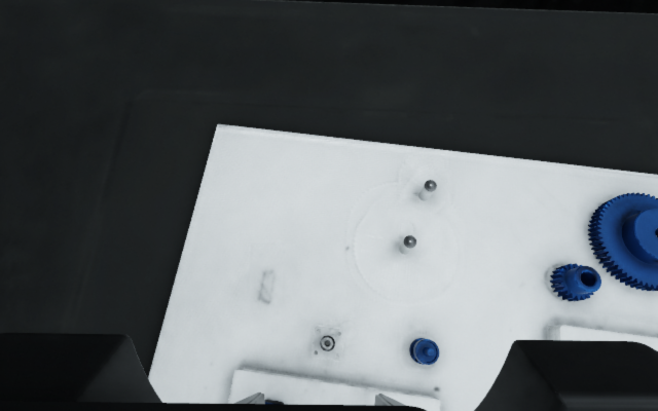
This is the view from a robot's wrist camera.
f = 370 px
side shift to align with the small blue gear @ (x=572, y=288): 0.148 m to the right
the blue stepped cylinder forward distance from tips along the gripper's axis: 0.048 m
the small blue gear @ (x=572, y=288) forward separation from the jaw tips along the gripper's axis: 0.076 m
